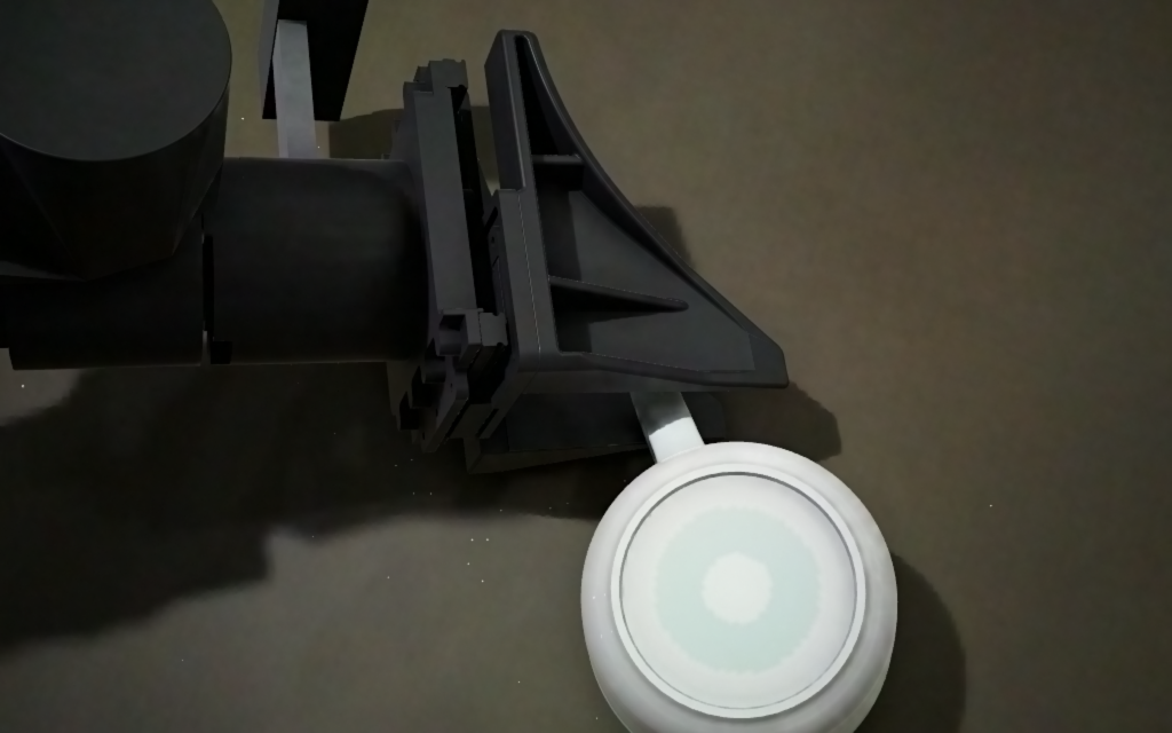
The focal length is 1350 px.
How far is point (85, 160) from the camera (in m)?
0.27
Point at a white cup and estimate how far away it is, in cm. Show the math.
Pixel: (696, 601)
Edge pixels: (585, 562), (891, 562)
Size in the image = 891 - 585 = 306 px
True size ≈ 7.6 cm
Depth = focal length · true size / size in the image = 1350 · 7.6 / 306 = 33.5 cm
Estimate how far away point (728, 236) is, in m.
0.45
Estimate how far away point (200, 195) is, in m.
0.32
